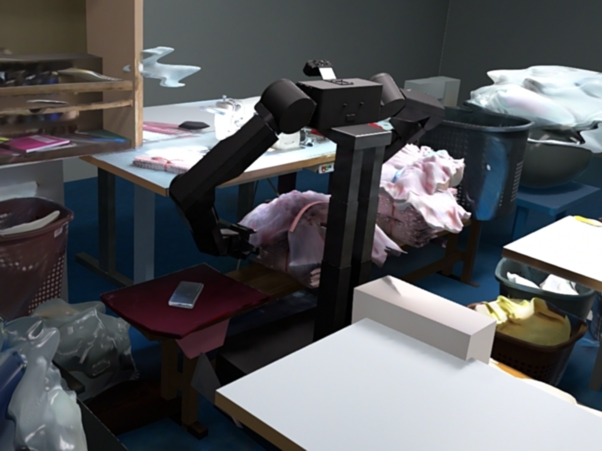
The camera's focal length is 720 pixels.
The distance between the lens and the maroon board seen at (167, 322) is 6.8 feet.
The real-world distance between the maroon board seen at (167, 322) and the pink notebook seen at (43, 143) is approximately 2.9 feet.
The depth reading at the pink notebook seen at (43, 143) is 8.3 feet.
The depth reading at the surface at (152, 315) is 7.0 feet.
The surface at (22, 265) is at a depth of 7.9 feet.
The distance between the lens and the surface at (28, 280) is 8.1 feet.
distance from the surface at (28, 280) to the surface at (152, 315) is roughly 2.0 feet
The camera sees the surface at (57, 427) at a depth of 5.5 feet.
